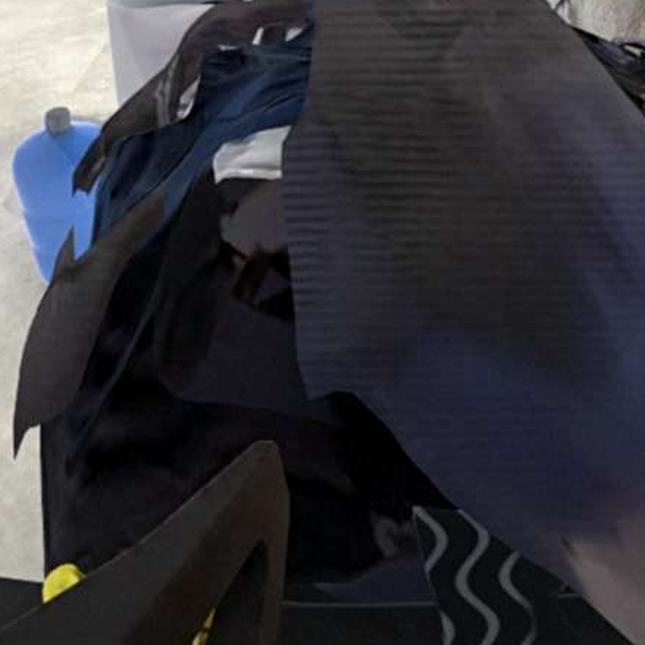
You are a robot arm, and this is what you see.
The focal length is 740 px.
the dark blue garment @ x=279, y=85 to the white cloth @ x=262, y=159 dist:
7 centimeters
range to the dark blue garment @ x=279, y=85:
43 centimeters
the spot at pixel x=435, y=9 depth:
39 centimeters
the spot at pixel x=400, y=321 → the spot at pixel x=224, y=448 length:
12 centimeters
spatial distance the spot at pixel x=187, y=293 to the spot at pixel x=456, y=629:
22 centimeters
farther from camera (the spot at pixel x=193, y=510 vs the spot at pixel x=224, y=448):
The spot at pixel x=224, y=448
the white cloth @ x=262, y=159 z distance from camera:
39 centimeters
